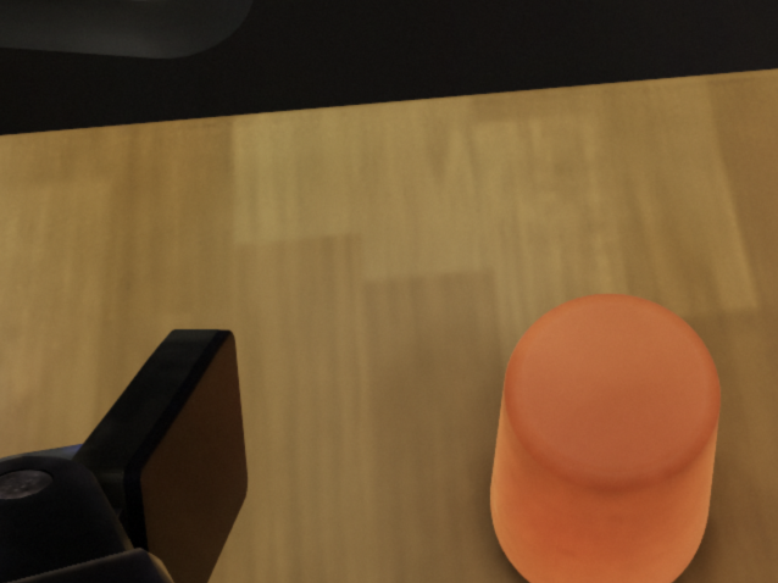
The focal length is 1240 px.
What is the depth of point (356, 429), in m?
0.242
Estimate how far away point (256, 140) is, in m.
0.277
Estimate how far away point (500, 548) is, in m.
0.230
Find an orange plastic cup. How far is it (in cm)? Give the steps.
Position in the image: (606, 449)
Endpoints: (497, 437), (713, 464)
Size in the image = √((713 - 497)² + (464 - 437)²) = 218 px
True size ≈ 3.4 cm
Distance from the camera = focal length × true size / size in the image = 1240 × 3.4 / 218 = 19.3 cm
